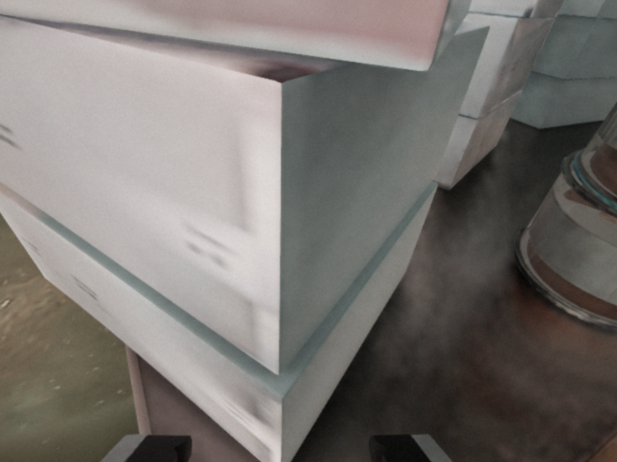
the spot at pixel (412, 418)/the spot at pixel (214, 367) closer to camera: the spot at pixel (214, 367)
nearest to cam (the spot at pixel (442, 302)|the spot at pixel (532, 4)): the spot at pixel (442, 302)
3D dist the spot at pixel (43, 164) to the spot at pixel (442, 302): 19.5 centimetres
camera proximity the spot at pixel (43, 164) vs the spot at pixel (28, 60): the spot at pixel (28, 60)
depth reading for the spot at pixel (351, 252): 8.5 centimetres
estimated 3D distance, the spot at pixel (214, 367) to the spot at pixel (412, 418): 9.4 centimetres
